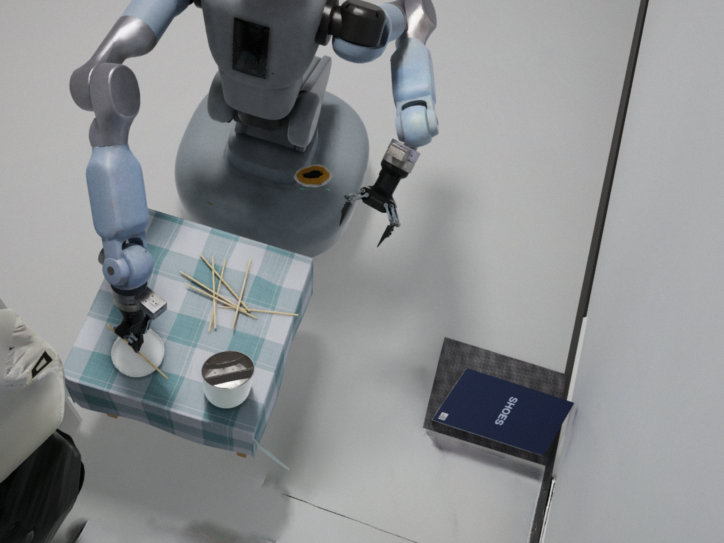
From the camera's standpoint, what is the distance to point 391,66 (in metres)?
1.95

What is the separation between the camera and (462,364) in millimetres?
2453

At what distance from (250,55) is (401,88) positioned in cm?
36.8

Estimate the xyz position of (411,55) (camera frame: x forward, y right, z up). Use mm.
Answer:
(1937, 119, 519)

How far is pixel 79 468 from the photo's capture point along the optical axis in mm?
1841

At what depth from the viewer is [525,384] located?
96.48 inches

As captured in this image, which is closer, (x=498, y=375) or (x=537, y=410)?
(x=537, y=410)

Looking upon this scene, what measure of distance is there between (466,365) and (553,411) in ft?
0.97

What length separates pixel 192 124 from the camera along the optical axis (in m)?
2.44

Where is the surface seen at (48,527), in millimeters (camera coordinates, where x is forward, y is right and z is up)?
(1710, -663, -541)

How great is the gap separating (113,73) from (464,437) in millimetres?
1421

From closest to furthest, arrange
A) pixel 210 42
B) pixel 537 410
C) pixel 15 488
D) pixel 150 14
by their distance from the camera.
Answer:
pixel 15 488
pixel 150 14
pixel 210 42
pixel 537 410

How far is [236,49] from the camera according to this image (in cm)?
174.3

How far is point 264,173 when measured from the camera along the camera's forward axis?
7.652ft

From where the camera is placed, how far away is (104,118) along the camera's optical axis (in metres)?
1.55

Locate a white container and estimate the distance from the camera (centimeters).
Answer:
(227, 366), 185.6 centimeters

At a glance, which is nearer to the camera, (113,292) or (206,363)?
(113,292)

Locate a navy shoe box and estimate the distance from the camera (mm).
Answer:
(469, 408), 2283 mm

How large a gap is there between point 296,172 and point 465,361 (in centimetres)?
76.8
